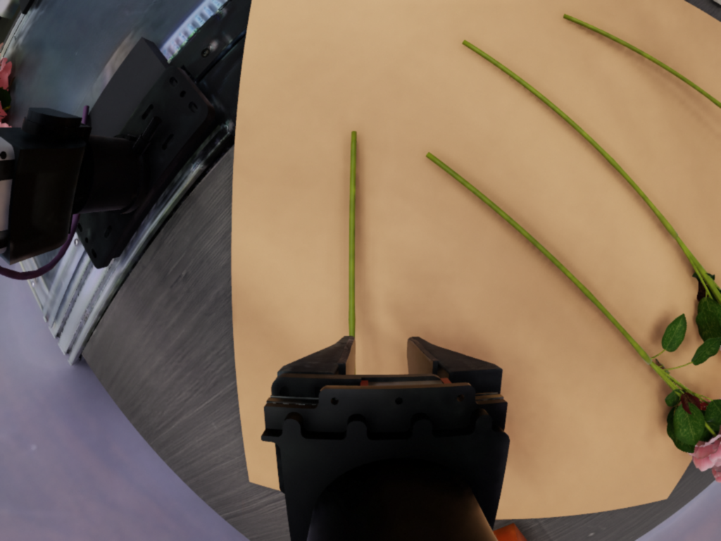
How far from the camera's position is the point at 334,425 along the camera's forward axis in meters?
0.101

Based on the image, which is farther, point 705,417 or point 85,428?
point 85,428

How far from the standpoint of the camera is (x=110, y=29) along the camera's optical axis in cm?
24.2

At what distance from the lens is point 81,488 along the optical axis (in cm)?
26.0

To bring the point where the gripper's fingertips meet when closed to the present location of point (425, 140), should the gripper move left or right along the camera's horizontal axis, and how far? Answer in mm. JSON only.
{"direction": "right", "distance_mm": 34}

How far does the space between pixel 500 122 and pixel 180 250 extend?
0.927 ft

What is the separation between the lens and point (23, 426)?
0.794ft

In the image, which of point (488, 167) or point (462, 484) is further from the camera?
point (488, 167)

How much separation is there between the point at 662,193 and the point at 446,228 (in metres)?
0.190

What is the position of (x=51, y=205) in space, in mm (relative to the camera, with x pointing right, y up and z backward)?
(-181, 38, -141)

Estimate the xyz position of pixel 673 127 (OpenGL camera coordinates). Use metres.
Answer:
(0.260, 0.119, -0.182)

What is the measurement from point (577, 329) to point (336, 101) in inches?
10.02

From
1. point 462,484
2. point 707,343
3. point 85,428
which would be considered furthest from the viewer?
point 85,428

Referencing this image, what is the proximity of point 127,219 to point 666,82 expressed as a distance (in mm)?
484

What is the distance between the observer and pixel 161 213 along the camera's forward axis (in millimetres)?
276

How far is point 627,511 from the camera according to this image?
261 mm

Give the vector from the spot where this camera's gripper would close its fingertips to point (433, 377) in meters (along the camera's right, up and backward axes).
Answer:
(0.014, 0.015, 0.083)

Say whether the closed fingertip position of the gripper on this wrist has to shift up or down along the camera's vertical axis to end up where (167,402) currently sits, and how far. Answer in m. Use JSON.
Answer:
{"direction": "down", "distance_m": 0.096}

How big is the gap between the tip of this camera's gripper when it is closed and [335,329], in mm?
76

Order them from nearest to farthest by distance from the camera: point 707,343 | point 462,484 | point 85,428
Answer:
point 462,484 → point 707,343 → point 85,428

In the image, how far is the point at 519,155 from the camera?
0.216 meters

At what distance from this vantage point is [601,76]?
18.9 cm

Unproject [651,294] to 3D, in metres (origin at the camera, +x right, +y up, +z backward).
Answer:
(0.244, -0.020, -0.214)

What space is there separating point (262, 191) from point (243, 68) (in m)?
0.104

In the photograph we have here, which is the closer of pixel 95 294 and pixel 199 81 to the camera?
pixel 199 81

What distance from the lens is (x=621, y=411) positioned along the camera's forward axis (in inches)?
9.35

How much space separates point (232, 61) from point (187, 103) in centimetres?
5.3
